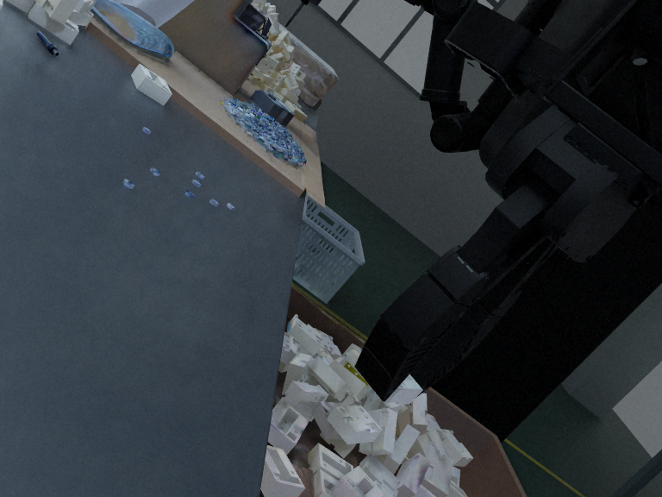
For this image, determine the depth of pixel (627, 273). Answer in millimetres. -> Its depth is about 1076 millimeters.
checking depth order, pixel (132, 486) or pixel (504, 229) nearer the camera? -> It's pixel (132, 486).
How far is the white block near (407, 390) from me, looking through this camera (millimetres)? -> It's 395 millimeters away.
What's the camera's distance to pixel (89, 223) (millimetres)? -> About 310 millimeters.
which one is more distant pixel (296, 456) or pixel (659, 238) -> Pixel (659, 238), it's more distant.
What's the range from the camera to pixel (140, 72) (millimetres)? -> About 584 millimeters.
